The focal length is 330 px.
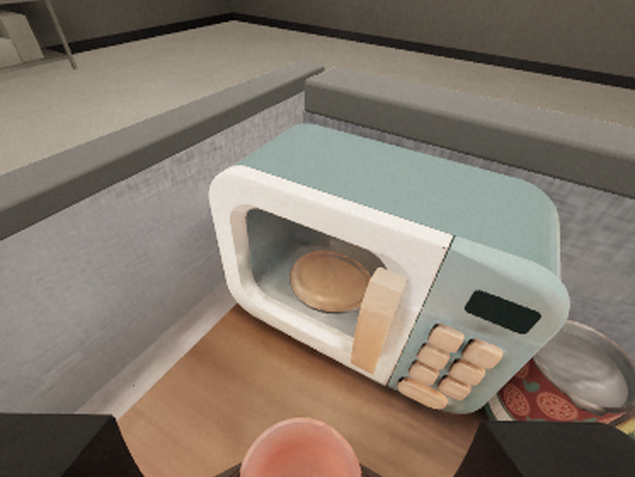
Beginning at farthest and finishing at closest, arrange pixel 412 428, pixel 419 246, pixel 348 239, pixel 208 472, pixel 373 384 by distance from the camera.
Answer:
pixel 373 384 > pixel 412 428 > pixel 208 472 > pixel 348 239 > pixel 419 246

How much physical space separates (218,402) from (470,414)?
193 mm

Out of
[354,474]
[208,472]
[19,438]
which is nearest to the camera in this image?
[19,438]

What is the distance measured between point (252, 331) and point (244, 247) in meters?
0.086

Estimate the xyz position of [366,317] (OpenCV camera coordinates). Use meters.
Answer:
(0.029, 0.048, 0.192)

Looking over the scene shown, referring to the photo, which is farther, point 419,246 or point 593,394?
point 593,394

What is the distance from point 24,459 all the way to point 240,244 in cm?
21.7

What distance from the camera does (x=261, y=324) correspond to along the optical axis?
0.976 feet

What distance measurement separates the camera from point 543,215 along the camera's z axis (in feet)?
0.624

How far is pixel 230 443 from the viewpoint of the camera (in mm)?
221

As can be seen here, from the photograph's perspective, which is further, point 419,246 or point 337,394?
point 337,394

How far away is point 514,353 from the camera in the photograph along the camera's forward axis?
175 mm

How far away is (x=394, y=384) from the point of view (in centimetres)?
24.8

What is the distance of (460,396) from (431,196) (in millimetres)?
132

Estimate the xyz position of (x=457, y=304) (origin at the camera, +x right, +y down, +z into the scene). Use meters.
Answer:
(0.074, 0.036, 0.175)

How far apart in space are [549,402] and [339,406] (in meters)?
0.136

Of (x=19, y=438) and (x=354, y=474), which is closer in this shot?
(x=19, y=438)

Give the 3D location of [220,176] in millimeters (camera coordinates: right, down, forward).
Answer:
(-61, -38, 210)

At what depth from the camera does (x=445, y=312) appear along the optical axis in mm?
183

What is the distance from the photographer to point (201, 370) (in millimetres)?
261

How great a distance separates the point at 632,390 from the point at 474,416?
0.316ft

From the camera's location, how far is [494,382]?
0.194 metres

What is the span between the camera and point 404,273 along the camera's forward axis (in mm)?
182
